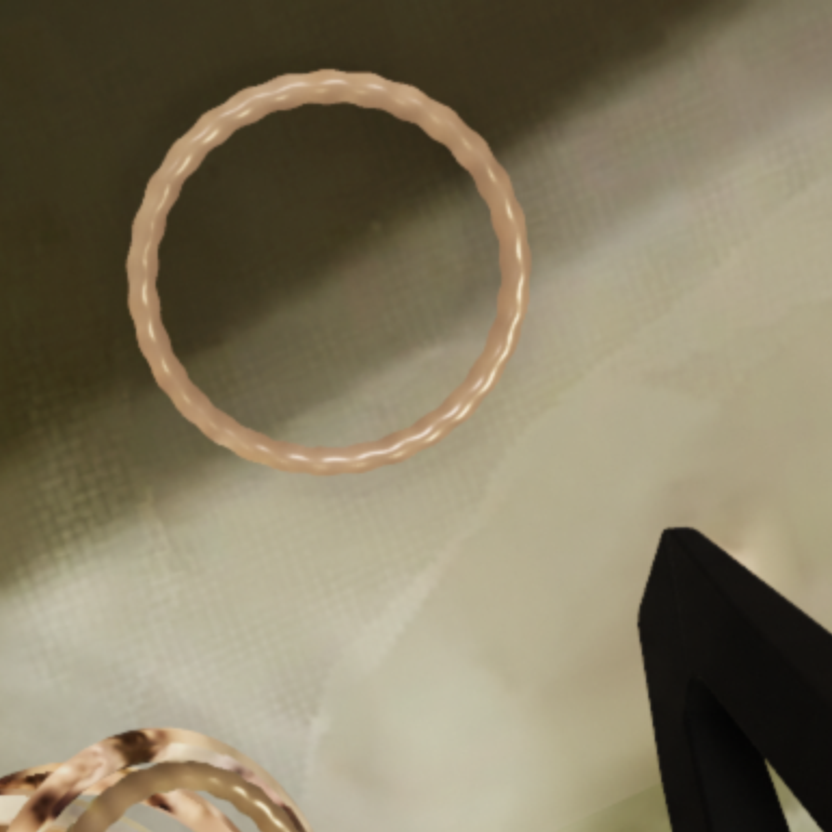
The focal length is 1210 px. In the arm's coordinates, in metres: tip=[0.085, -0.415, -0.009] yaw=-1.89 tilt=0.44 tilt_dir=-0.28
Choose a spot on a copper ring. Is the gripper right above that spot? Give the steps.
Copper ring: pixel (323, 85)
Spot straight below the gripper: (285, 451)
Error right in the image ≈ 0.005 m
Error up in the image ≈ 0.050 m
Image right, in the arm's axes = (cos(yaw), sin(yaw)) = (cos(-1.89), sin(-1.89)) = (-0.314, -0.949)
Image up, in the arm's axes = (-sin(yaw), cos(yaw)) = (0.949, -0.314)
Move = error right × image right + error up × image up = 0.005 × (-0.314, -0.949) + 0.050 × (0.949, -0.314) = (0.046, -0.020) m
Target = tip + move = (0.085, -0.415) + (0.046, -0.020) = (0.131, -0.435) m
Length of the move = √(0.046² + (-0.020)²) = 0.050 m
Lined up (within 0.02 m)? 0.050 ≥ 0.02, so no
